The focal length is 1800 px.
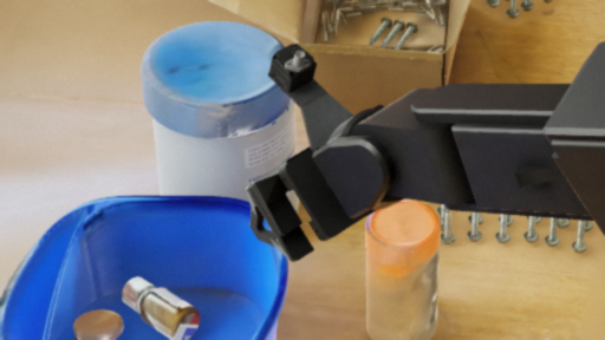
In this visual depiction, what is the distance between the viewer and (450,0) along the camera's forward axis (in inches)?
75.14

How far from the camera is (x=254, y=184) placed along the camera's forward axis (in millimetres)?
1336

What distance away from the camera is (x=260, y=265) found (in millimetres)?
1538

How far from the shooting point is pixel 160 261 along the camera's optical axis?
1.57 meters

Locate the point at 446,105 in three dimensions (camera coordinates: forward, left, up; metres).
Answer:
(1.201, -0.096, 0.043)

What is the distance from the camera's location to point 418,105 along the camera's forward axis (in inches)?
47.98

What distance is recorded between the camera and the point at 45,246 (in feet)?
4.92

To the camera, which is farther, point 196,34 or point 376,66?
point 376,66

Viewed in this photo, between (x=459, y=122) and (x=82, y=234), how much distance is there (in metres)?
0.46

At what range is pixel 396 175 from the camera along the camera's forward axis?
4.124 ft

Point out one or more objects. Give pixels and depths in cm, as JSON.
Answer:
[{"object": "jar", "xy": [399, 311], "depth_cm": 149.6}, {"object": "small bottle", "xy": [154, 311], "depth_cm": 153.3}, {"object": "screw", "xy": [473, 237], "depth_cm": 163.2}]

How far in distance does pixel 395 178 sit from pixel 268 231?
6.66 inches

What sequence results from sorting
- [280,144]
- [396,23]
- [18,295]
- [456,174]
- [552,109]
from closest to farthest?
[552,109] → [456,174] → [18,295] → [280,144] → [396,23]

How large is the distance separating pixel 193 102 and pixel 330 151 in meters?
0.27

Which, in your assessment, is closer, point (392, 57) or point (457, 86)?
point (457, 86)

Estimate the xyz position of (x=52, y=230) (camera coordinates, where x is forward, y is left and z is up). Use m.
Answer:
(1.505, 0.209, -0.051)

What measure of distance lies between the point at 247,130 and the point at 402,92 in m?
0.25

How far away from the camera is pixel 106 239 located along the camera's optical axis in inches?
61.11
